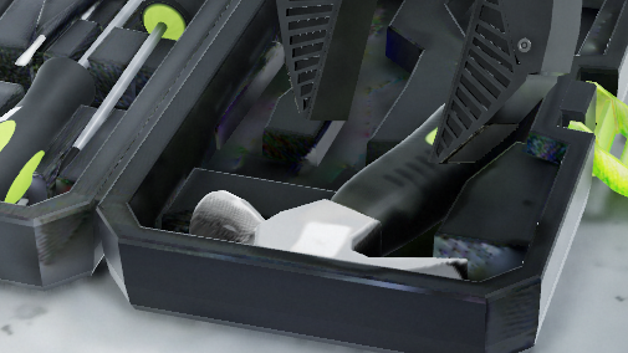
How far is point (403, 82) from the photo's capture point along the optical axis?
787 millimetres

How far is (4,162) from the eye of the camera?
0.702m

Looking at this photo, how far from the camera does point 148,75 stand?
767 mm

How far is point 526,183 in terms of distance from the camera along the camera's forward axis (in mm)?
693

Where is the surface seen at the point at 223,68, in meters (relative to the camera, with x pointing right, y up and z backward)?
(-0.034, 0.041, -0.751)

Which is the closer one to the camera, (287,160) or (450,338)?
(450,338)

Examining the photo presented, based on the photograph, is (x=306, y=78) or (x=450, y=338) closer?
(x=450, y=338)

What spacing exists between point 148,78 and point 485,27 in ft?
0.533

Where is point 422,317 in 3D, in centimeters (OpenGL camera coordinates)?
(3.5, -4.5, -64.0)

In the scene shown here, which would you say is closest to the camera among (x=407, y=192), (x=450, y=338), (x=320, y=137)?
(x=450, y=338)

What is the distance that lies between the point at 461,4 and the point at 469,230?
0.177m

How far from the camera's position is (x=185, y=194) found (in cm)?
70.7

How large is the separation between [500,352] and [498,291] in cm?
2.6

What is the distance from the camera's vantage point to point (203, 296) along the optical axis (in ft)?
2.182

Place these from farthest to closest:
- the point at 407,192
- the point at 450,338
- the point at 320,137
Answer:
the point at 320,137
the point at 407,192
the point at 450,338

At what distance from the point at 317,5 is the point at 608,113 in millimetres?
119

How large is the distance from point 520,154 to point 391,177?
0.051m

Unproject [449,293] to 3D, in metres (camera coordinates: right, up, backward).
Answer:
(0.043, -0.037, -0.631)

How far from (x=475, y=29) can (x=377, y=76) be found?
13.3 cm

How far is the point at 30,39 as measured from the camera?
2.582 feet

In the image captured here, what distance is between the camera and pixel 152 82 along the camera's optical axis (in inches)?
29.08

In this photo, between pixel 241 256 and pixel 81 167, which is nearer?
pixel 241 256

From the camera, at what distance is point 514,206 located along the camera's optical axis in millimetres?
682
